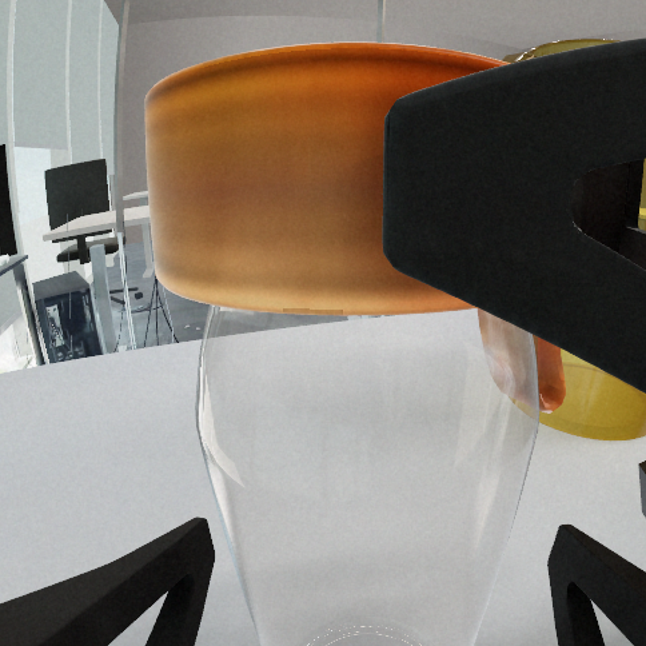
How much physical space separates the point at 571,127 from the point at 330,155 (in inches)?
0.90

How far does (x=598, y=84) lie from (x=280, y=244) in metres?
0.034

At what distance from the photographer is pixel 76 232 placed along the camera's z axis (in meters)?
1.688

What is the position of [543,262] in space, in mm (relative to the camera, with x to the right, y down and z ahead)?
(17, -5, 34)

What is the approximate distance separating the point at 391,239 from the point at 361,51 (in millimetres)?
20

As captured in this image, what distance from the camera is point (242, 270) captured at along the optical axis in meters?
0.051

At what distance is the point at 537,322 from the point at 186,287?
4.1 centimetres

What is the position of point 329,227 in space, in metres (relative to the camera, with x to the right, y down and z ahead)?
(0.000, -0.010, 0.047)

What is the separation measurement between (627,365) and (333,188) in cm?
3.2

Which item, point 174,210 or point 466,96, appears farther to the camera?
point 174,210

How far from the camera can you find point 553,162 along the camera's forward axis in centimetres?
3.2

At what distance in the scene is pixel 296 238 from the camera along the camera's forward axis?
4.8 cm

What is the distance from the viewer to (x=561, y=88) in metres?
0.029

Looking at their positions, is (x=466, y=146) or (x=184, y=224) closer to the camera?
(x=466, y=146)

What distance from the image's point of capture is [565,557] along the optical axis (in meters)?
0.087

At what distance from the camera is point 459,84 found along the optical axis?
0.105 ft

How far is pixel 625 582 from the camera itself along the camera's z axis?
2.35 inches

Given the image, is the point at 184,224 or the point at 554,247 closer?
the point at 554,247

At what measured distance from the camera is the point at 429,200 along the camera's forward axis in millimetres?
36

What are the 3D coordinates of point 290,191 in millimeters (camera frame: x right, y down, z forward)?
(-3, -13, 46)
